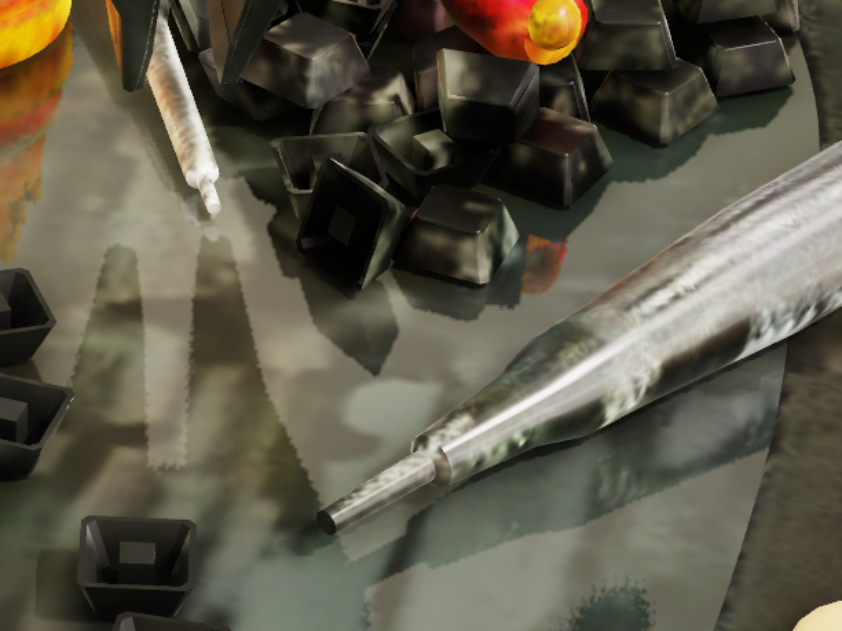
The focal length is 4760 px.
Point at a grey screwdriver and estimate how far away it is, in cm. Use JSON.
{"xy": [765, 260], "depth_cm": 78.3}
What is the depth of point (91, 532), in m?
0.741
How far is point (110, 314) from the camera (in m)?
0.804
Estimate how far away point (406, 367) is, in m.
0.792
